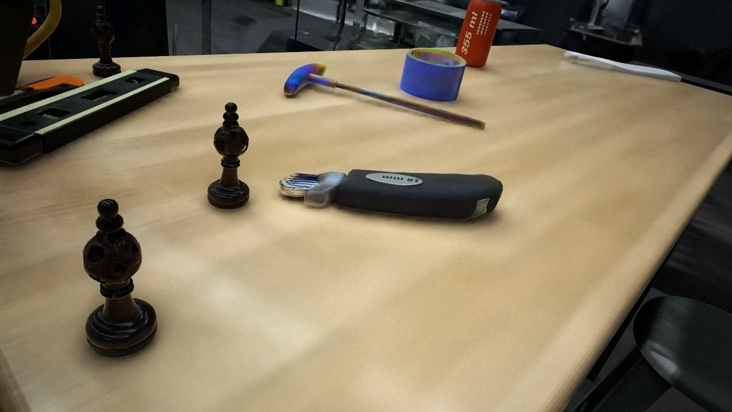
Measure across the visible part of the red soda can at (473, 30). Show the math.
True size ≈ 6.4 cm
Opposite edges: (461, 27), (493, 37)
Apparent size = √((493 - 461)² + (37 - 27)²) = 34 px
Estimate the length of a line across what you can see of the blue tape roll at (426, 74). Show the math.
True size ≈ 8.4 cm
Opposite edges: (403, 68), (462, 80)
Apparent size = √((462 - 403)² + (80 - 68)²) = 60 px
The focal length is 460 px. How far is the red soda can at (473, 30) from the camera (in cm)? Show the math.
Depth = focal length × true size / apparent size = 460 × 6.4 / 34 = 86.6 cm
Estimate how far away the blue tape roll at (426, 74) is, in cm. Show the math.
Depth = focal length × true size / apparent size = 460 × 8.4 / 60 = 64.4 cm
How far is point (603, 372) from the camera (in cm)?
162.6
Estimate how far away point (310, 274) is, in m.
0.265
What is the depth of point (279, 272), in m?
0.263
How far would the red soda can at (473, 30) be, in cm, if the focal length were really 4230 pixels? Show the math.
Depth = focal length × true size / apparent size = 4230 × 6.4 / 34 = 796.2 cm
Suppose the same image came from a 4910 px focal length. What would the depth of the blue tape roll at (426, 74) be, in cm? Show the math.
Depth = focal length × true size / apparent size = 4910 × 8.4 / 60 = 687.4 cm
